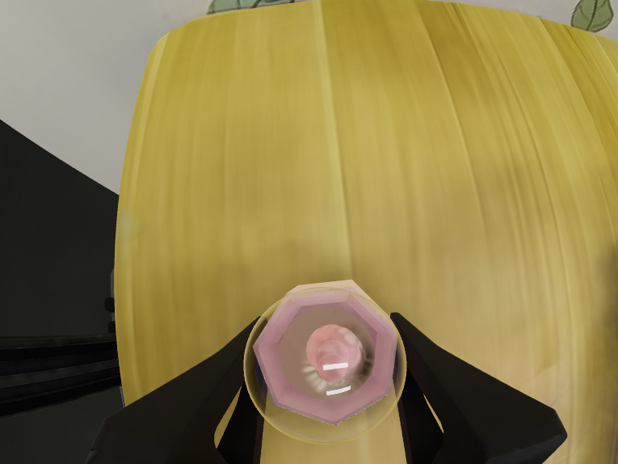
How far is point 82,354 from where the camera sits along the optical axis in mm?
416

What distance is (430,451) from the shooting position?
3.12 inches

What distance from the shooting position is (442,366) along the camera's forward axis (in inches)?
2.69

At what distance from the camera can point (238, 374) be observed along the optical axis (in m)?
0.08

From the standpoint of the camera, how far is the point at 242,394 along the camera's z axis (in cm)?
9.9

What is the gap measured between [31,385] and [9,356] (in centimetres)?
6.3

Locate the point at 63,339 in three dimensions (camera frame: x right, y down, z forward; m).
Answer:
(-0.396, 0.169, 0.381)

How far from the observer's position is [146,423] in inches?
1.93

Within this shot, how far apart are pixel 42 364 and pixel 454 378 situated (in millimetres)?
523

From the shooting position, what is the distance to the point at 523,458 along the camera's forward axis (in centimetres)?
3.9

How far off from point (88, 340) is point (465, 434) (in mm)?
593

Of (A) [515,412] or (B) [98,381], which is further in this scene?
(B) [98,381]

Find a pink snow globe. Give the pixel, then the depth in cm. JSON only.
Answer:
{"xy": [330, 386], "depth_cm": 5.9}

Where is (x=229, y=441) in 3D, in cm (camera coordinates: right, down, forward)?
(-2.8, 6.9, 8.7)

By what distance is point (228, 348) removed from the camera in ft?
0.28

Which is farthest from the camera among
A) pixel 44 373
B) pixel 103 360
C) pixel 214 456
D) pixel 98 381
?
pixel 103 360

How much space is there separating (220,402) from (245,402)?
0.04 meters

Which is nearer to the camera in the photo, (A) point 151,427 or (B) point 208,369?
(A) point 151,427
